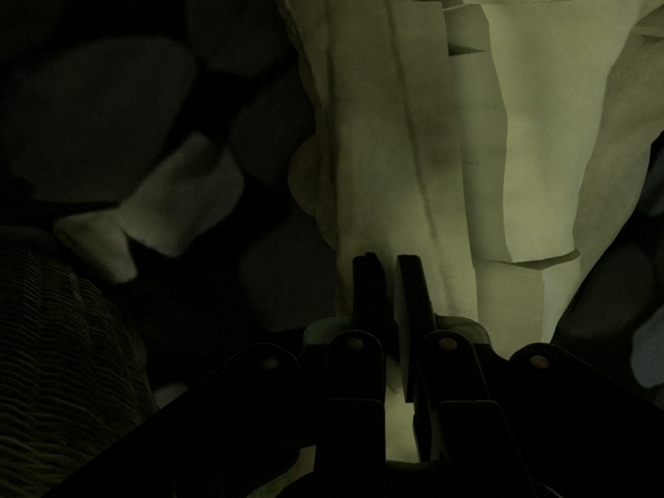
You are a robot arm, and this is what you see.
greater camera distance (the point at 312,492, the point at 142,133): The point at 142,133.
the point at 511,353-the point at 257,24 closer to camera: The point at 511,353.
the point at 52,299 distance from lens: 35.5 cm.
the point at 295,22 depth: 22.6 cm.
